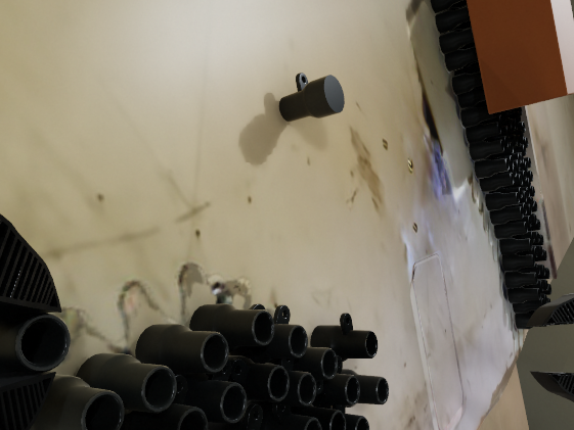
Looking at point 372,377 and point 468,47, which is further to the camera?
point 468,47

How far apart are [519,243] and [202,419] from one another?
26.51 inches

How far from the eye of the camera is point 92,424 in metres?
0.196

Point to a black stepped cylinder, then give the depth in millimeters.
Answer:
(11, 332), 157 millimeters

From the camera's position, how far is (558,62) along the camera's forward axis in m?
0.621

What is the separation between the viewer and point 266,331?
0.270 meters

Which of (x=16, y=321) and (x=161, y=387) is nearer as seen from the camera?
(x=16, y=321)

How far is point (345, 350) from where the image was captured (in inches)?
13.85

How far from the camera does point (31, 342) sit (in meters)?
0.178

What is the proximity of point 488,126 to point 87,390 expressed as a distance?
2.159 ft

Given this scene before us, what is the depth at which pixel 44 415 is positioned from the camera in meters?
0.189

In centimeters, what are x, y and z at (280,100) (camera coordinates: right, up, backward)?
(-0.5, 8.2, -37.4)

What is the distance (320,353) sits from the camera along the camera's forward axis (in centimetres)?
30.3

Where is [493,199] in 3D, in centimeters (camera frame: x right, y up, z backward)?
(29.6, 2.2, -75.4)

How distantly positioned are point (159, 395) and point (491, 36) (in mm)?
613

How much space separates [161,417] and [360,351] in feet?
0.536

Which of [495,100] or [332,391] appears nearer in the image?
[332,391]

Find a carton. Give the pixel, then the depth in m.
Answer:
(524, 52), 0.638 m

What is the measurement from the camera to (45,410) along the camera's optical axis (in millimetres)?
189
